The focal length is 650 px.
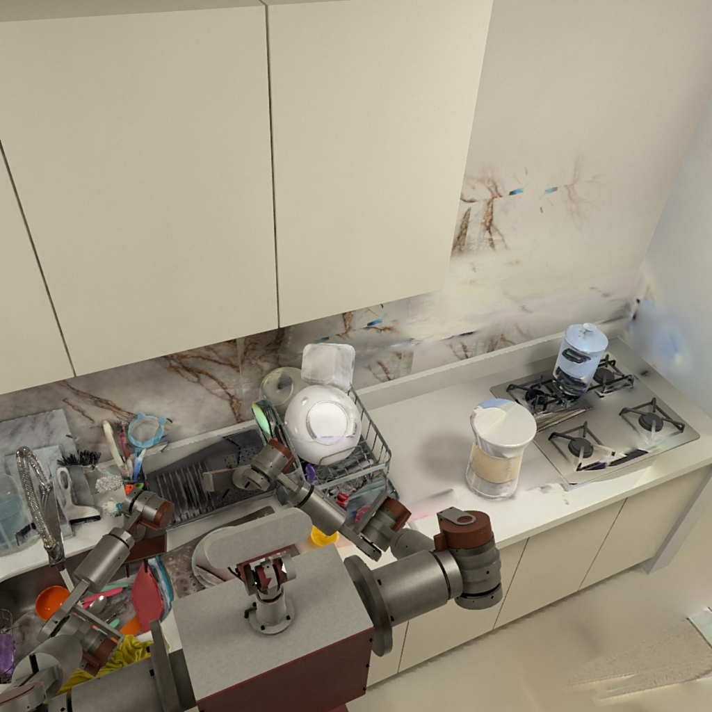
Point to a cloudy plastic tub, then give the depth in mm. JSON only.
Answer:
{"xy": [315, 362], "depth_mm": 1885}

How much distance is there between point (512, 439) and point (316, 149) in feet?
3.363

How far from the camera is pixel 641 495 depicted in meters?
2.312

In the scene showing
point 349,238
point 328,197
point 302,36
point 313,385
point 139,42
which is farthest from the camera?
point 313,385

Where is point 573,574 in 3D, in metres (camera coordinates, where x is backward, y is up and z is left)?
(-2.540, -0.848, -0.846)

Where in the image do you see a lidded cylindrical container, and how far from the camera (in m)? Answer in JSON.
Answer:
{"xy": [585, 351], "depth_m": 2.209}

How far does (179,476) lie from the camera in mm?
2064

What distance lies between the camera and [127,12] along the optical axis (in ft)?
3.314

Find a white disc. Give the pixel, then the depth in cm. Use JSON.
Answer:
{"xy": [516, 429], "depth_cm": 191.0}

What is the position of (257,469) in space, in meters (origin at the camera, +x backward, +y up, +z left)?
(-1.497, -0.260, 0.225)

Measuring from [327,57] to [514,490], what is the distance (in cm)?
143.6

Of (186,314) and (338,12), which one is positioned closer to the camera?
(338,12)

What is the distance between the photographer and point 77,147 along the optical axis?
109.5 cm

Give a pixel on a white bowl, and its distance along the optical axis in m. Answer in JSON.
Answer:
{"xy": [328, 415], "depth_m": 1.866}

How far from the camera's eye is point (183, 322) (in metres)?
1.410

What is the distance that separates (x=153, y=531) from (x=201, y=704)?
0.804m

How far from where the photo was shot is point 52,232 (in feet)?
3.830

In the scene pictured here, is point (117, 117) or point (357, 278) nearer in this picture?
point (117, 117)

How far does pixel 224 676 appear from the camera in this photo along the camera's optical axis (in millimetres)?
965

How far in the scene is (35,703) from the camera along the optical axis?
0.965 metres

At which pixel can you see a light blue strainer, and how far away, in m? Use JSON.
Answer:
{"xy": [147, 433], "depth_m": 1.956}

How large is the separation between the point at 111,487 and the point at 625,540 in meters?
1.901

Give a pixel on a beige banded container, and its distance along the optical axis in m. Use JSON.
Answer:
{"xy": [487, 462], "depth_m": 1.960}
